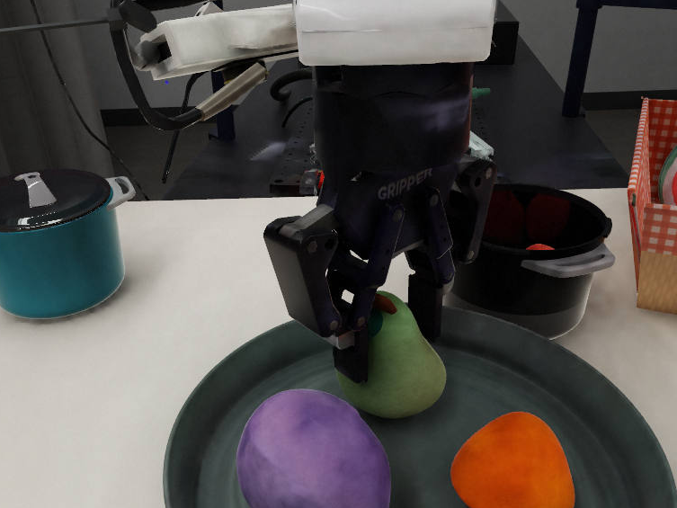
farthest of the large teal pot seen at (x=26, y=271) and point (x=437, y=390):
The large teal pot seen at (x=26, y=271).
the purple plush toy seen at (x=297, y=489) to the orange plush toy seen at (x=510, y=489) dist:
9.8cm.
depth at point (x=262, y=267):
56.0cm.
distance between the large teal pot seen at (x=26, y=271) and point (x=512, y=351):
34.9cm.
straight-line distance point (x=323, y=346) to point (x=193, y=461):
12.4cm.
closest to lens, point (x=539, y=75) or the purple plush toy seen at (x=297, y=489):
The purple plush toy seen at (x=297, y=489).
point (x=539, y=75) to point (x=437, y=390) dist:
112.5cm.
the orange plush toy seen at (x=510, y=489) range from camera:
28.8cm.
